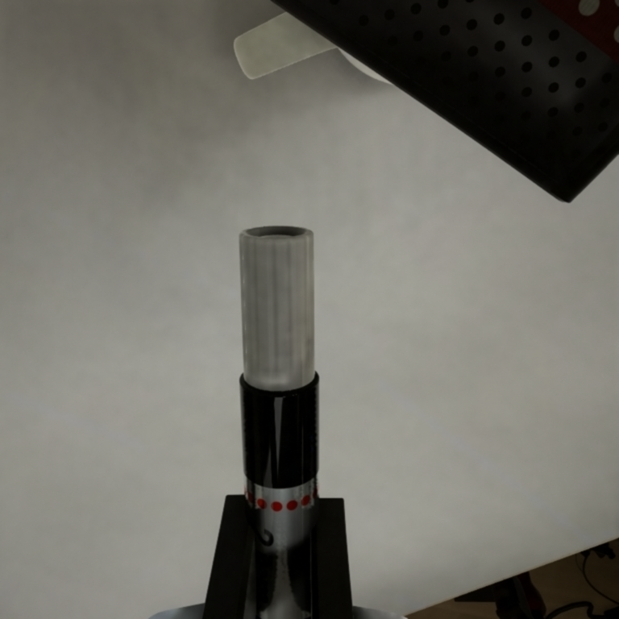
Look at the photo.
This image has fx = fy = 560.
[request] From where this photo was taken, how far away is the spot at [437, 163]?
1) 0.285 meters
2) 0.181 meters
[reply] 1
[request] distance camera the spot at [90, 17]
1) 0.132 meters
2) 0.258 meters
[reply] 2
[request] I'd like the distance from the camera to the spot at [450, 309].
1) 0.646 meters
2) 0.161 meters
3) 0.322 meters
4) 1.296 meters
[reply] 3
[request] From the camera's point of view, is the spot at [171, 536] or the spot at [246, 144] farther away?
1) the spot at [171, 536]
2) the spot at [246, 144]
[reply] 1
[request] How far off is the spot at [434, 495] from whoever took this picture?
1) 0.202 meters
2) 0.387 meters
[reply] 2
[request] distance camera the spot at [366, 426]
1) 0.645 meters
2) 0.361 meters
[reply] 2
